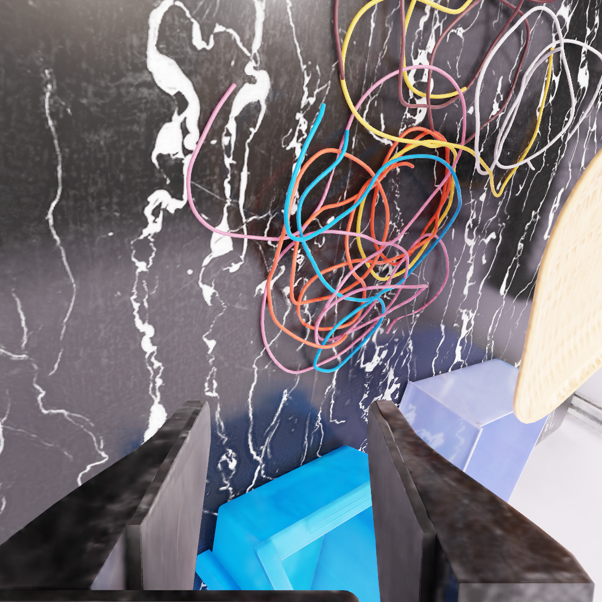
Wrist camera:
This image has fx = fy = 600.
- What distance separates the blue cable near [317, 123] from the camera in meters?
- Depth: 0.285 m.
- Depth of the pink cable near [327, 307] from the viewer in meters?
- About 0.368 m from the camera.
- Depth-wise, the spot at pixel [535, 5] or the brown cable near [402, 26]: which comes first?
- The brown cable near [402, 26], by the look of it.
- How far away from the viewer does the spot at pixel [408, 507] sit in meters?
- The spot at pixel [408, 507] sits about 0.112 m away.
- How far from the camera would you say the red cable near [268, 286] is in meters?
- About 0.343 m.
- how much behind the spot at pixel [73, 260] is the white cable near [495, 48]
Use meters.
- It's 0.101 m farther away.
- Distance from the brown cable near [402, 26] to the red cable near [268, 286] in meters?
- My estimate is 0.156 m.
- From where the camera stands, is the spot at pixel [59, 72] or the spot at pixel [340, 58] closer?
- I'd say the spot at pixel [59, 72].
